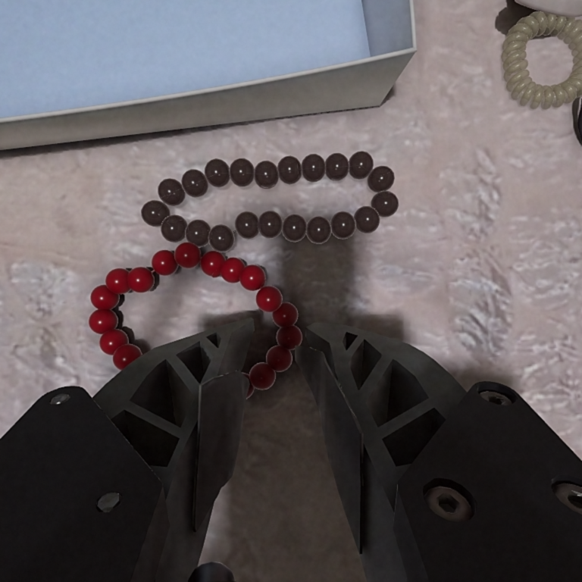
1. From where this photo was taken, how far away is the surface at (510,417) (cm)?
around 6 cm
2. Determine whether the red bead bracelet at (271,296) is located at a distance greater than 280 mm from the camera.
no
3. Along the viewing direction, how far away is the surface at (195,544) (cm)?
around 7 cm
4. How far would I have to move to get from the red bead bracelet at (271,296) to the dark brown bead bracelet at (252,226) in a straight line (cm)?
around 3 cm
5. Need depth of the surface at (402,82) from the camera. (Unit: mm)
around 155 mm
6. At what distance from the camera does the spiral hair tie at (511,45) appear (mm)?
around 149 mm
